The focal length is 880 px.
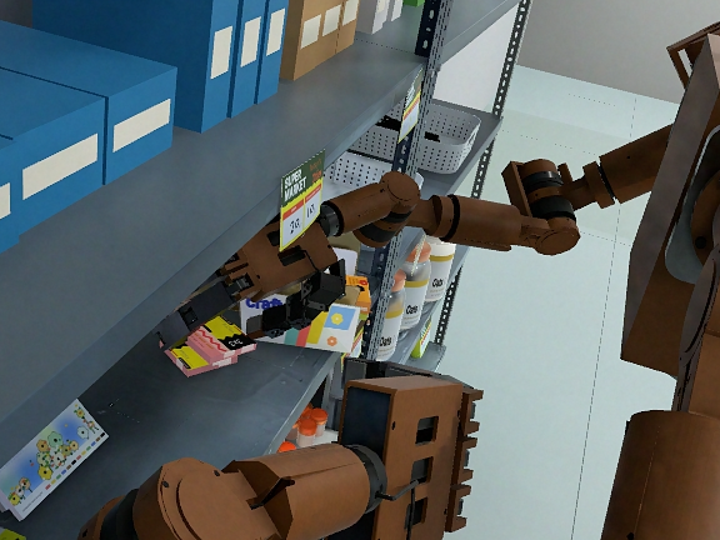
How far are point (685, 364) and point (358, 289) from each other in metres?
0.727

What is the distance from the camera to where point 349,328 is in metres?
1.263

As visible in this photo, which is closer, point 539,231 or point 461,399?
point 461,399

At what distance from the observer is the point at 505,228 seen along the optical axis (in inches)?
51.63

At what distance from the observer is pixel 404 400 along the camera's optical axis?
0.553 meters

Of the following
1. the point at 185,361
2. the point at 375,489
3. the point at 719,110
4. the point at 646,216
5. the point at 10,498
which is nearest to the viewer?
the point at 375,489

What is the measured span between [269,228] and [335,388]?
30.77 inches

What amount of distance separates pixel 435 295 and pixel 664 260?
137.6 cm

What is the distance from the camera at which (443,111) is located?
2188 millimetres

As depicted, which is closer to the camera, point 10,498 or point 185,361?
point 10,498

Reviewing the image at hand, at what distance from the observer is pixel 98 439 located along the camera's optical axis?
101.8 cm

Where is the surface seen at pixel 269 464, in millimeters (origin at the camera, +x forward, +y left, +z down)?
(438, 45, 97)

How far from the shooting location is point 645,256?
98.6cm

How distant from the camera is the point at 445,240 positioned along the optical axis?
131.1 cm

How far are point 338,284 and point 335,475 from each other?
631 mm

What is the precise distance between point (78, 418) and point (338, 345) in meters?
0.401

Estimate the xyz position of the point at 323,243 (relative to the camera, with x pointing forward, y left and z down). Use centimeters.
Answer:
(112.4, 4.7, -3.4)

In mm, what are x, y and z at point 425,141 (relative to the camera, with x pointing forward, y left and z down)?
(1953, -145, -283)

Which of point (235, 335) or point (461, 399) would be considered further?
point (235, 335)

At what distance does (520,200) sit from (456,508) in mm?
815

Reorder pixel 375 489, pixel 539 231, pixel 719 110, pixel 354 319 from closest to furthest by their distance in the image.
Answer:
pixel 375 489, pixel 719 110, pixel 354 319, pixel 539 231

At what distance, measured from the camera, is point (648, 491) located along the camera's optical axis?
535 mm

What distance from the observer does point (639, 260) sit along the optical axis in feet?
3.409
